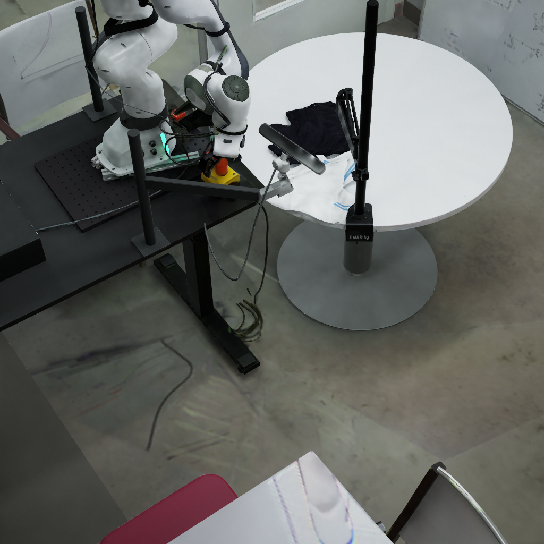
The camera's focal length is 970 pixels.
5 meters: is the spot at (163, 5) farther than that from the camera?
=> Nope.
Say the depth of the black stand near (363, 222). Answer in m.
=> About 2.76 meters.
Kindly provide the distance between the spot at (256, 175) and the black stand near (363, 222). Answer in m.
=> About 0.37 meters.
Order the spot at (313, 181) and the spot at (328, 281) by distance to the camera: which is closest?
=> The spot at (313, 181).
I'd like to know how much farther the spot at (256, 175) is than the spot at (246, 91) from where the camera is. Answer in m.
=> About 0.57 meters.
By what amount is the spot at (500, 62) deeper than the spot at (510, 497), in m?
=> About 1.14 meters.
Calculate the distance from the spot at (328, 281) to the spot at (500, 62). Answer in m.
=> About 1.33 meters.
